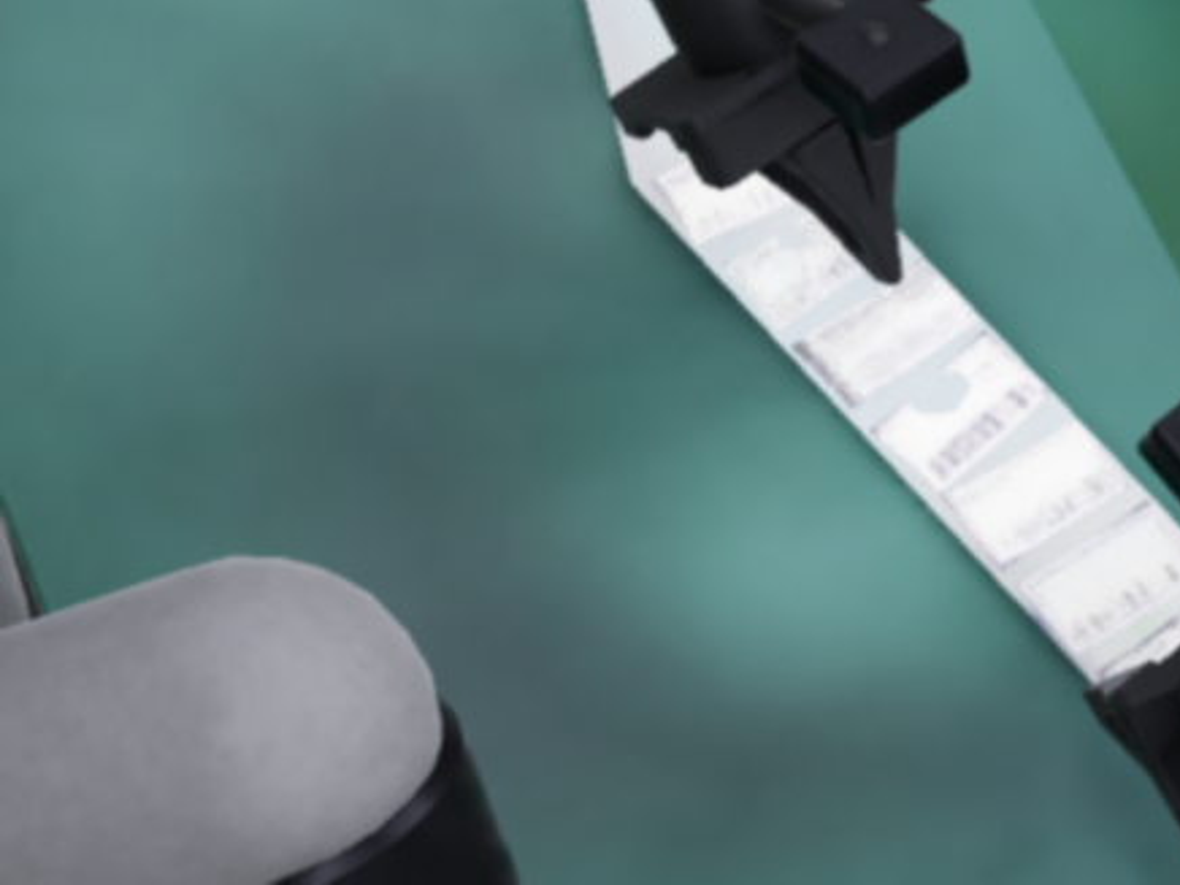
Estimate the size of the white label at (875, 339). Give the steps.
Real size ≈ 5.8 cm
Endpoints: (822, 376), (952, 287)
Size in the image = √((952 − 822)² + (376 − 287)²) = 158 px
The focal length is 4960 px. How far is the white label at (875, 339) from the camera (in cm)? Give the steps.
Distance from the camera = focal length × real size ÷ size in the image = 4960 × 5.8 ÷ 158 = 182.1 cm
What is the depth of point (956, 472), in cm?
171.2
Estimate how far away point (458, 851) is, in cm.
109.6
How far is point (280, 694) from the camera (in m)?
1.07
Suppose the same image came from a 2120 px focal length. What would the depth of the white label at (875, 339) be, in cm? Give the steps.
Distance from the camera = focal length × real size ÷ size in the image = 2120 × 5.8 ÷ 158 = 77.8 cm
